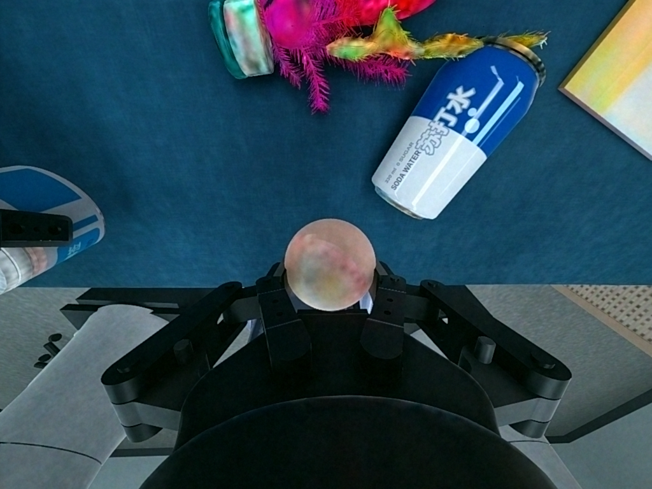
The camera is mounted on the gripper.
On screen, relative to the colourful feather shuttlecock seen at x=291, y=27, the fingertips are lower.
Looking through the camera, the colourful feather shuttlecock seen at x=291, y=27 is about 0.12m away.
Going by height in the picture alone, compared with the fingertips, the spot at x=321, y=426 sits lower.
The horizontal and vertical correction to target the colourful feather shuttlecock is 0.02m left and 0.16m up.
